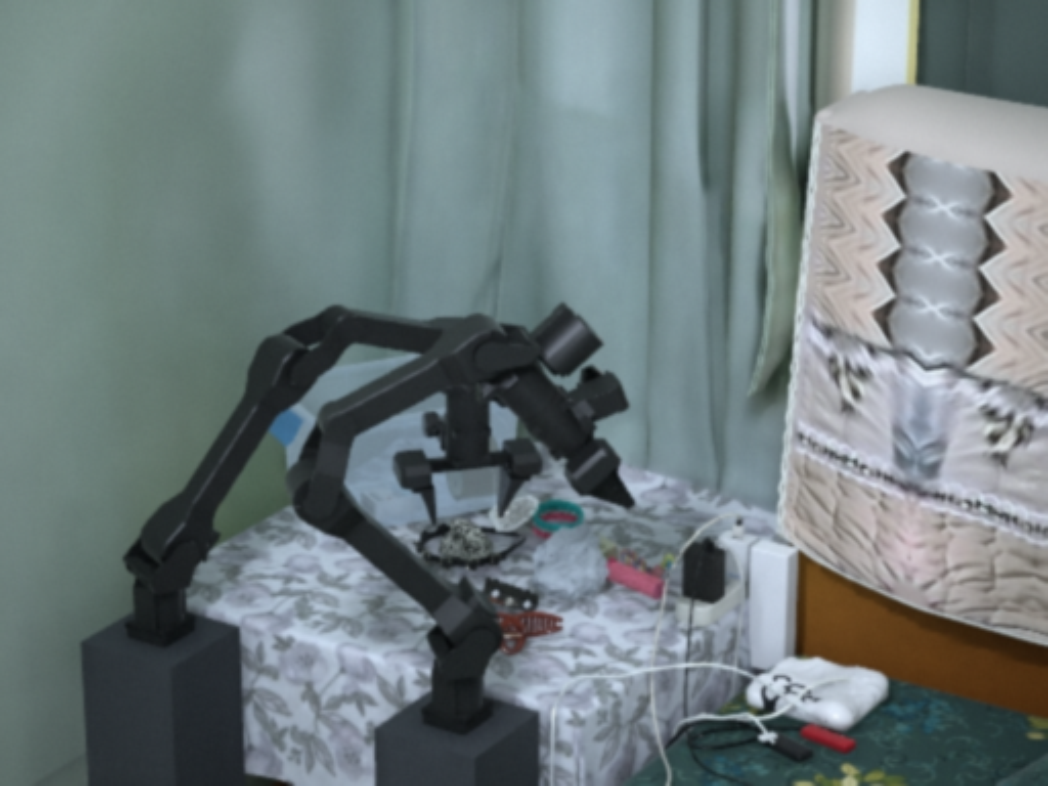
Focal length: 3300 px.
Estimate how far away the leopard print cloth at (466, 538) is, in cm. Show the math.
Physical span ~ 6.5 cm
Opposite edges: (444, 534), (493, 544)
Span in the image = sqrt((493 - 444)**2 + (544 - 534)**2) = 50 px
Distance = focal length * physical span / span in the image = 3300 * 6.5 / 50 = 429.0 cm
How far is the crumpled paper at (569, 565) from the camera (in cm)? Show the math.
Physical span ~ 10.7 cm
Opposite edges: (542, 593), (599, 536)
Span in the image = sqrt((599 - 542)**2 + (593 - 536)**2) = 81 px
Distance = focal length * physical span / span in the image = 3300 * 10.7 / 81 = 435.9 cm
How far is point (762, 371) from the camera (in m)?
4.280
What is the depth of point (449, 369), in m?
3.686
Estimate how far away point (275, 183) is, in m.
4.449
